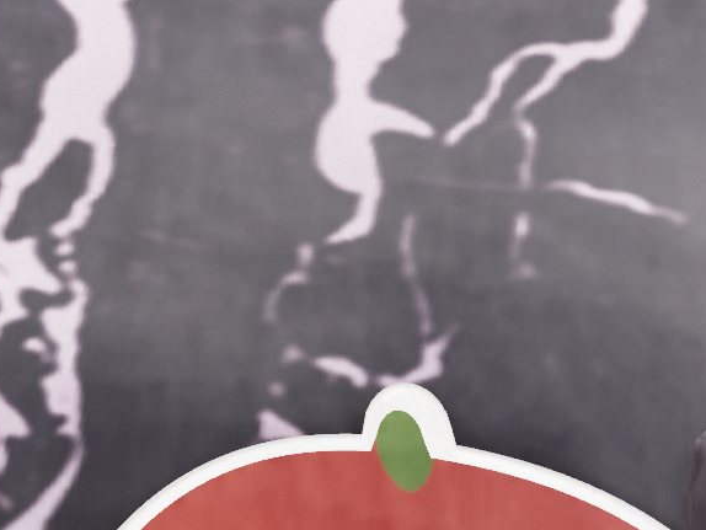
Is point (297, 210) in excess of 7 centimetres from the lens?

yep

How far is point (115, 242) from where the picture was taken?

13.5 centimetres

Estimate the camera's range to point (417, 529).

12.3 centimetres

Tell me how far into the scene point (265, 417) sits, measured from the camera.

13.0 centimetres

